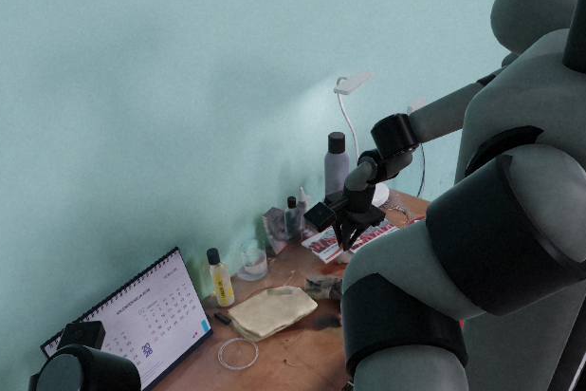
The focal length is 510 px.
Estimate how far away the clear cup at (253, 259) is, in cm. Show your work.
True size ~ 7.0 cm
Edges: (251, 240), (255, 274)
Size in the image = sqrt((255 - 251)**2 + (274 - 240)**2) = 34 px
Distance from the camera = focal length * true size / size in the image = 510 * 7.0 / 34 = 105.0 cm
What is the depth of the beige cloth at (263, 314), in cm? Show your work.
True size ~ 15.2 cm
Edges: (234, 330), (305, 292)
Size in the image = sqrt((305 - 234)**2 + (330 - 292)**2) = 81 px
Distance from the camera = focal length * true size / size in the image = 510 * 15.2 / 81 = 95.7 cm
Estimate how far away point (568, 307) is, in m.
0.439
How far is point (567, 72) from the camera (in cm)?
38.7
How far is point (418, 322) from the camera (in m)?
0.349
